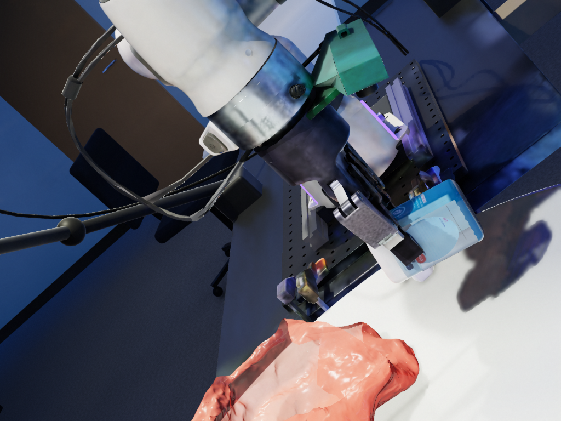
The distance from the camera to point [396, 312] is 969 mm.
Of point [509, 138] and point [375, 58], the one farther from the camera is point [509, 138].
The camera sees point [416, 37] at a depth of 1613 mm.
